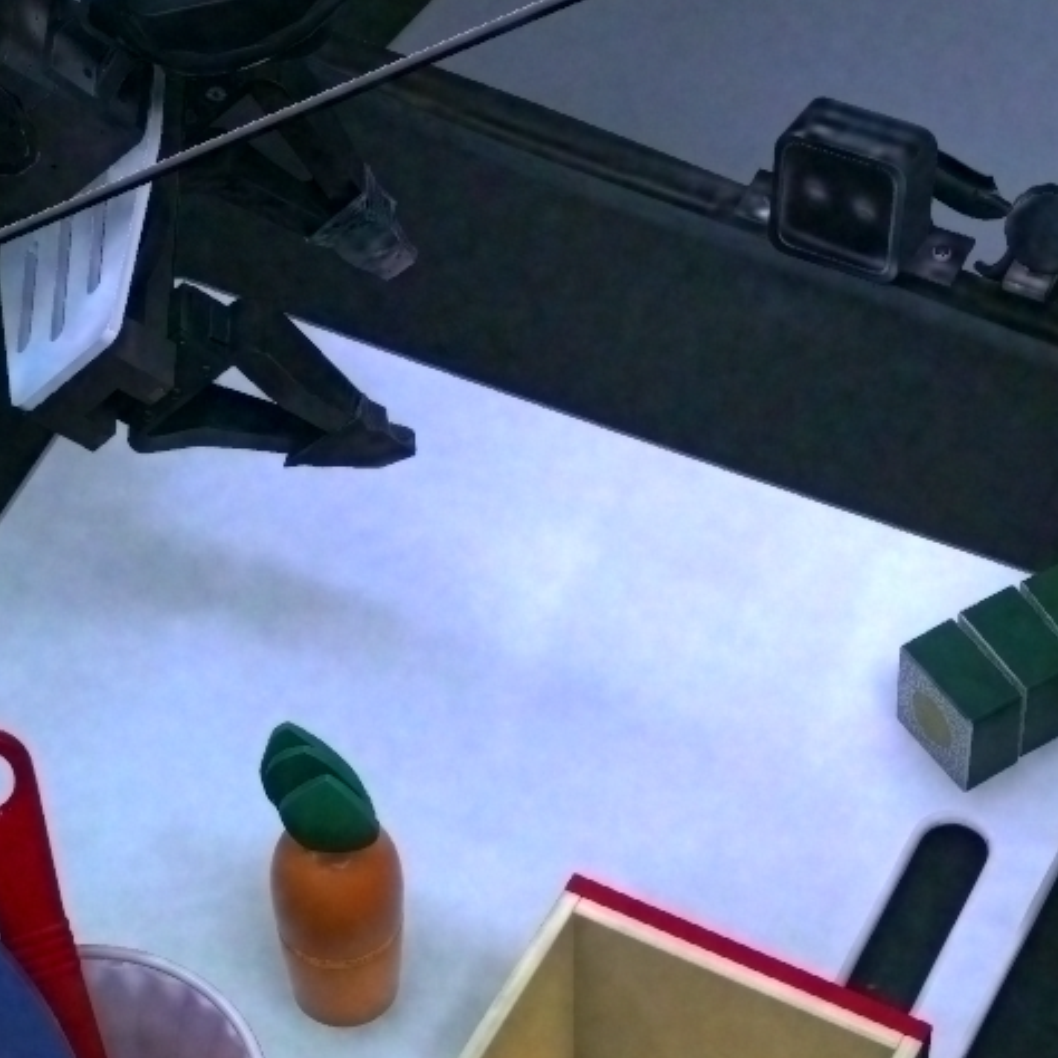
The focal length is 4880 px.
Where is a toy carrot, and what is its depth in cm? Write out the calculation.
Location: (331, 864)
Edge pixels: (276, 844), (390, 834)
Span in pixels = √((390 − 276)² + (844 − 834)²) = 114 px
Real span ≈ 3.3 cm
Depth = focal length × real span ÷ span in pixels = 4880 × 3.3 ÷ 114 = 141.3 cm
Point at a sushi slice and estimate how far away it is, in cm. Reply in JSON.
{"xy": [1021, 639], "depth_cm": 150.3}
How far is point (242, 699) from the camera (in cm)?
153.0
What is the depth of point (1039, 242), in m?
1.64
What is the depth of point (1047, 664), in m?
1.50
